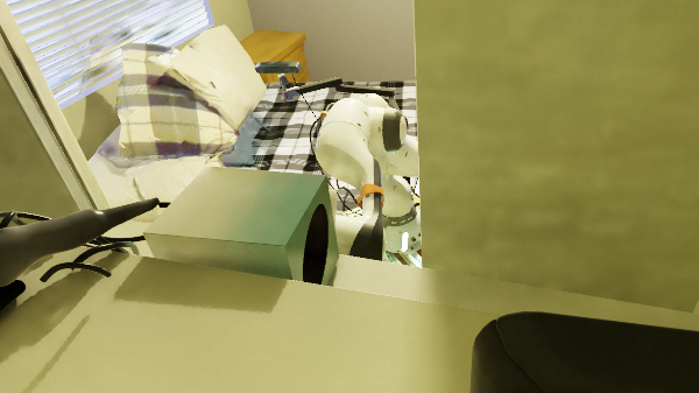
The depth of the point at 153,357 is 0.379 m.
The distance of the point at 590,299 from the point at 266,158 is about 2.277 m.
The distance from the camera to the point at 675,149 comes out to 0.712 m.
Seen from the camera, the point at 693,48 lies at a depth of 0.632 m.
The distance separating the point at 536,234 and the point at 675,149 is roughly 0.277 m.
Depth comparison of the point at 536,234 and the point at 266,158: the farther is the point at 266,158.
